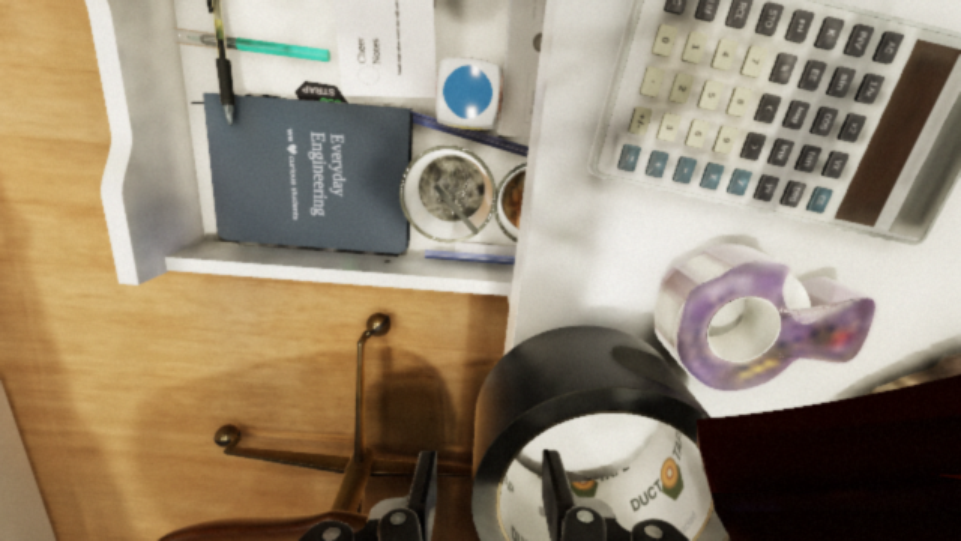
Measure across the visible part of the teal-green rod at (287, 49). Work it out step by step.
Real size ≈ 9.1 cm
Edges: (225, 41), (330, 56)
Size in the image = √((330 - 225)² + (56 - 41)²) = 106 px
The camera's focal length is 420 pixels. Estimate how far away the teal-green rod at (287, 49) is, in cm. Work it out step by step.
Depth = focal length × real size / size in the image = 420 × 9.1 / 106 = 36.1 cm
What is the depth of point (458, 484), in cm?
116.5
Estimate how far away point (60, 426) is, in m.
1.114
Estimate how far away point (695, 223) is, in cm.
17.3
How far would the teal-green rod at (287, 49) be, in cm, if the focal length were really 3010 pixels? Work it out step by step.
Depth = focal length × real size / size in the image = 3010 × 9.1 / 106 = 258.4 cm
